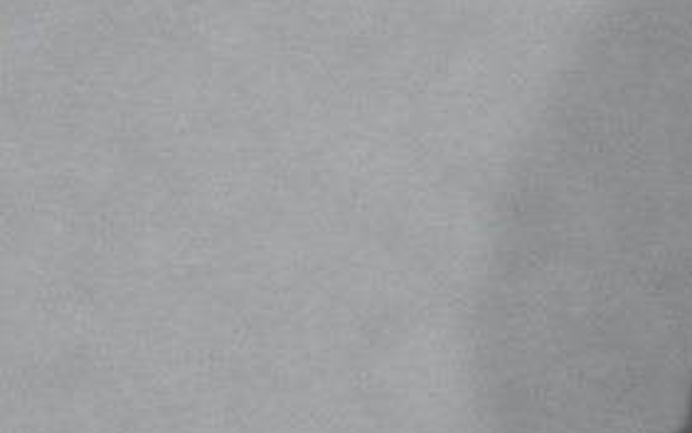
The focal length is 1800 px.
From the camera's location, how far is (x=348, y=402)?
1.016m

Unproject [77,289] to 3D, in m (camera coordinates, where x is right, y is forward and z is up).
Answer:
(-0.149, 0.990, -0.040)

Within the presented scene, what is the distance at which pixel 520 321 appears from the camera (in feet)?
3.276

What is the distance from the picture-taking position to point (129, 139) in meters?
0.959

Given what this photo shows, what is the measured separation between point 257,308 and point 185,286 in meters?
0.042

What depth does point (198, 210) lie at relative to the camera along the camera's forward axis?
0.974m

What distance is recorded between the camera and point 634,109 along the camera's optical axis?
0.956 metres

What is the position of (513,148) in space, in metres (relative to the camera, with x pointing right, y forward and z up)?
(0.089, 0.963, 0.036)

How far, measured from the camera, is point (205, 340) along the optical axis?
3.286 feet

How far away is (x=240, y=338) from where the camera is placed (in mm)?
1001

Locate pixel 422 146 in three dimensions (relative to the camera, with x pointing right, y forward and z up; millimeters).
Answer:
(40, 962, 37)

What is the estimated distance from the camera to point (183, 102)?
37.48 inches

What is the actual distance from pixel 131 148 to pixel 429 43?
168 mm

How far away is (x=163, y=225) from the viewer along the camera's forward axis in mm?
977
